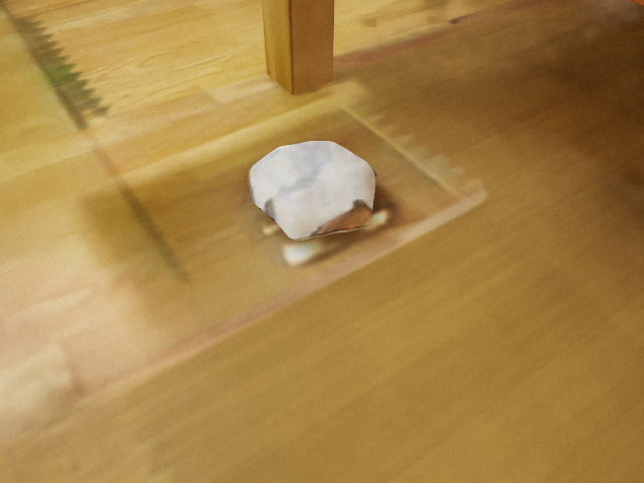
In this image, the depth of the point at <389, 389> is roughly 0.418 meters.
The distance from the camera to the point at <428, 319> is 0.463 meters.
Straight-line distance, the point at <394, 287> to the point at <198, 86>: 0.387 meters.
